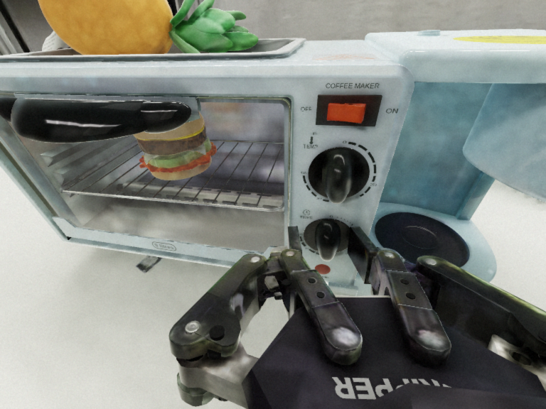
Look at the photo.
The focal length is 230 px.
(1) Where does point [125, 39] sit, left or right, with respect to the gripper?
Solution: left
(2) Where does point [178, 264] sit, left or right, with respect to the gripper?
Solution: left
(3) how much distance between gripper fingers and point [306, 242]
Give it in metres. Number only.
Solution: 0.018
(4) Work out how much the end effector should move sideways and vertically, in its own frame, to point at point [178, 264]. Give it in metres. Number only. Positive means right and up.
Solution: [-0.147, -0.074]
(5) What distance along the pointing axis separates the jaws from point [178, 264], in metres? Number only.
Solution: 0.081
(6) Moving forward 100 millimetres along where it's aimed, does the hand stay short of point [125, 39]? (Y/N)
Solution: N.
